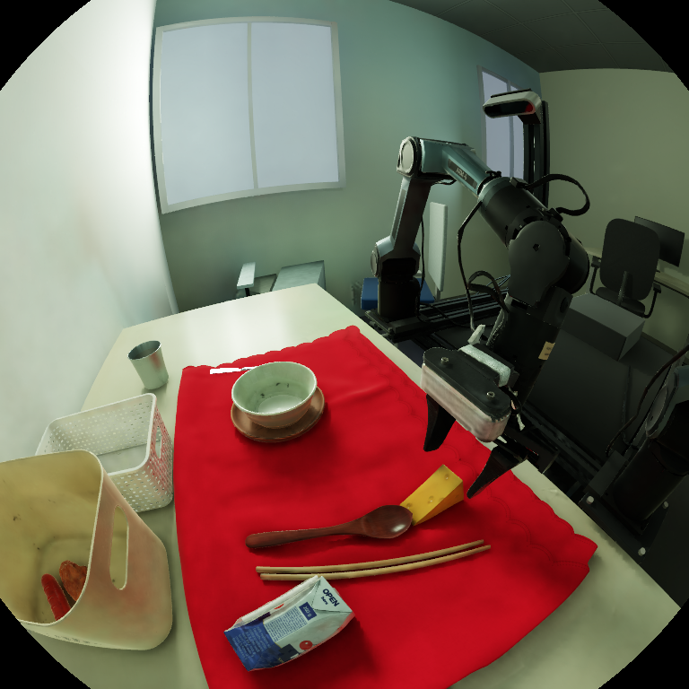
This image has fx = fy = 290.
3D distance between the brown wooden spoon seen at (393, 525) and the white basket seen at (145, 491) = 28.7 centimetres
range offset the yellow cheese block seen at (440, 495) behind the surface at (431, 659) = 13.9 centimetres
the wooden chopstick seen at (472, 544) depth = 23.8 centimetres
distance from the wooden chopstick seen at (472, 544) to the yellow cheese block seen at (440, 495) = 6.7 centimetres
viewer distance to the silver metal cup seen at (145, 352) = 52.7 centimetres
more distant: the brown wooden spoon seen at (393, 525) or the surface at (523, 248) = the brown wooden spoon seen at (393, 525)
